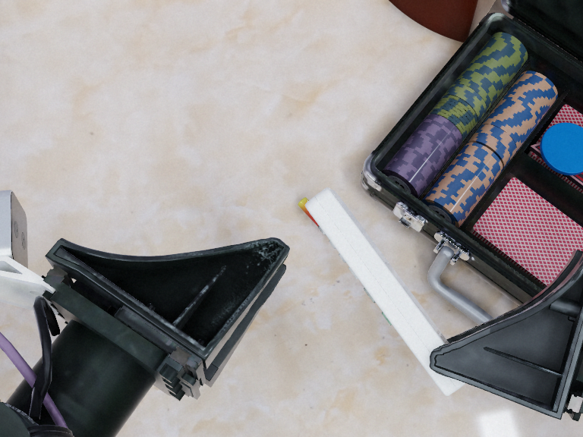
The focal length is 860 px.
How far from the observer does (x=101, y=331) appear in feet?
1.438

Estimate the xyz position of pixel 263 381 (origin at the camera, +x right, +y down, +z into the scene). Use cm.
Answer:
(-2.3, 13.3, 70.6)

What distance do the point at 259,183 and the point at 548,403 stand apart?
342 mm

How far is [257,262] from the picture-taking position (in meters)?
0.472

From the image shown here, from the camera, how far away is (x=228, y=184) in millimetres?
761

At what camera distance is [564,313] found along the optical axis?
0.497 m

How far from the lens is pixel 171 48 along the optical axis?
80.3 cm

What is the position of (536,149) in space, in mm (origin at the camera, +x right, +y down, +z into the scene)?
(217, -61, 763)

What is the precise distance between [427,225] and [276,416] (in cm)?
20.2

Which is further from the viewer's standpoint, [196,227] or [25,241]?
[196,227]

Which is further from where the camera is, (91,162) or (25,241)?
(91,162)

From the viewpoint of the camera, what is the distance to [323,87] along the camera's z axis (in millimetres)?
797

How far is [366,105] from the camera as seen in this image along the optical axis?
793 millimetres

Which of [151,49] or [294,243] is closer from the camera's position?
[294,243]

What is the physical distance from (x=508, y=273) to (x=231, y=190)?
9.72 inches

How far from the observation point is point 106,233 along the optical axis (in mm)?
741

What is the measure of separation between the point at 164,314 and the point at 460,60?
1.416ft
